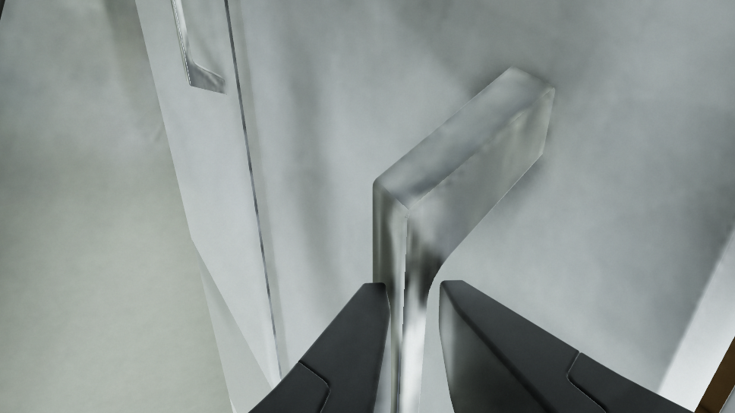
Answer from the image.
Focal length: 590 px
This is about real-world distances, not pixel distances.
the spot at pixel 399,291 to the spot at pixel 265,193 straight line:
39 cm
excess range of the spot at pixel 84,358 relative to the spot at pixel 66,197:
18 cm
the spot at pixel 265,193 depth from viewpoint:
48 cm
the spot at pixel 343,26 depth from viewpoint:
15 cm
